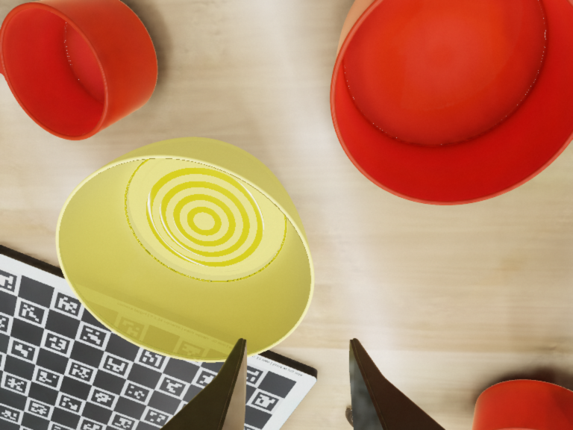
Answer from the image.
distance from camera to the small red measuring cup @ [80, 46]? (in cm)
23.2 cm
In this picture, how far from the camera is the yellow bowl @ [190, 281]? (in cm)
29.9 cm
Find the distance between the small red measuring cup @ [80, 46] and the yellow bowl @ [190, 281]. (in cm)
13.5 cm
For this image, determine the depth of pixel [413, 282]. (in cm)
29.0 cm
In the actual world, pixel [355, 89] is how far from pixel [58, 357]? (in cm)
26.5 cm
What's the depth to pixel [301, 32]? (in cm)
22.2 cm
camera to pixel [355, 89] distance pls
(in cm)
23.1 cm
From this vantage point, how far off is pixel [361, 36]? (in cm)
21.8 cm
